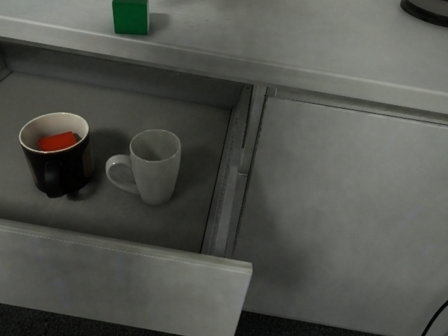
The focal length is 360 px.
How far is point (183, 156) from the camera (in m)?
0.64
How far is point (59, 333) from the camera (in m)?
1.01
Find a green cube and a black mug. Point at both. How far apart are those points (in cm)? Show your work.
Green cube: pixel (135, 6), depth ~ 52.2 cm
Black mug: pixel (67, 166), depth ~ 50.7 cm
Difference across the image ~ 24.9 cm
Depth difference = 52.2 - 50.7 = 1.5 cm
Distance = sqrt(difference across the image**2 + depth difference**2) = sqrt(24.9**2 + 1.5**2) = 24.9 cm
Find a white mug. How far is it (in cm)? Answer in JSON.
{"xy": [152, 163], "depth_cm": 47.6}
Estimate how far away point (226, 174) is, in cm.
54.0
